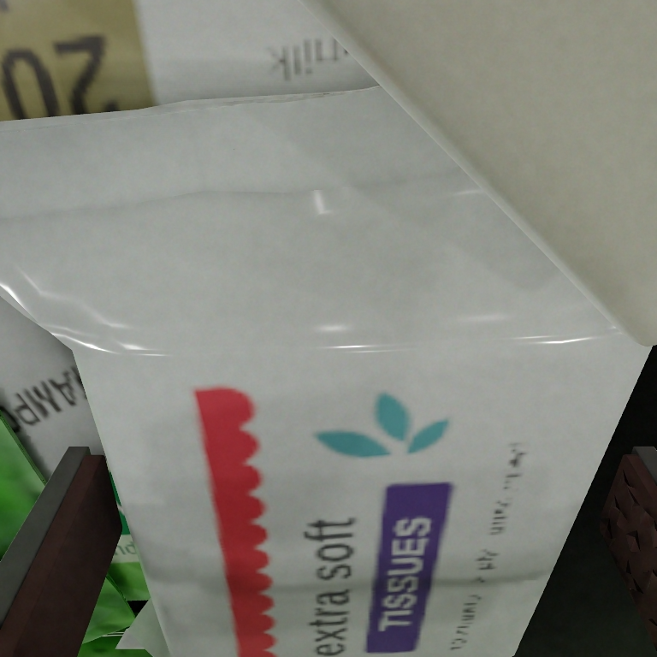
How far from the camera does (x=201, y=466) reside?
8.4cm

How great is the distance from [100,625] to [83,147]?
5.79 inches

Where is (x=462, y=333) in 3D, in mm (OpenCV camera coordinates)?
(16, 1, 73)

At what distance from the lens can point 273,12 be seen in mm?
75

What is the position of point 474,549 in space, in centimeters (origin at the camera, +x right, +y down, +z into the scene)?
(2.4, 3.6, 10.1)

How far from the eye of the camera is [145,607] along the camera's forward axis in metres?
0.141

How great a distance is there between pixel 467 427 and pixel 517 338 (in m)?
0.015

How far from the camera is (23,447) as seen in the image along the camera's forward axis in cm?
11.9

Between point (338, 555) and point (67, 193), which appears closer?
point (67, 193)

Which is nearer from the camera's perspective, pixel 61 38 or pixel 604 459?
pixel 61 38

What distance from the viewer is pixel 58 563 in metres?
0.088

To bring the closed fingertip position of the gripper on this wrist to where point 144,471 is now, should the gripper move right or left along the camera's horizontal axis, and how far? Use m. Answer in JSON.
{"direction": "left", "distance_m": 0.031}

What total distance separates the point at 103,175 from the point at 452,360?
0.150ft

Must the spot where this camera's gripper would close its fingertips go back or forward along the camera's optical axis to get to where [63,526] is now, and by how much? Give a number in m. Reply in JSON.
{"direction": "back", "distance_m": 0.019}

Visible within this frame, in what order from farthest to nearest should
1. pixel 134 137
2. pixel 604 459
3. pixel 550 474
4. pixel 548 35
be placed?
pixel 604 459 > pixel 550 474 > pixel 134 137 > pixel 548 35

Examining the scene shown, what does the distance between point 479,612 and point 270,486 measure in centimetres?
5.4

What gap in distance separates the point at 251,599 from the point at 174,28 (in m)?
0.090

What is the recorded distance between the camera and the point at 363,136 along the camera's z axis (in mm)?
71

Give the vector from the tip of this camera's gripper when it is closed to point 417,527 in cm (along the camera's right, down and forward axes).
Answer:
(0.8, 0.1, -1.5)

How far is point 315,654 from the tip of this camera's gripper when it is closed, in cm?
3.7

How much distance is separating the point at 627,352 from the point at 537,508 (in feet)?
0.104

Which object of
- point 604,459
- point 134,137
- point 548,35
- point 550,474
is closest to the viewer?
point 548,35

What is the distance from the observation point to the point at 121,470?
8.6 centimetres

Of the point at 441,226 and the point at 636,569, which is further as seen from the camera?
the point at 636,569

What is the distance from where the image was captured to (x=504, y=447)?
0.084 meters

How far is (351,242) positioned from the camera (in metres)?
0.074

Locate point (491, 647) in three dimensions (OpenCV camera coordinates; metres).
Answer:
(0.033, 0.064, 0.123)
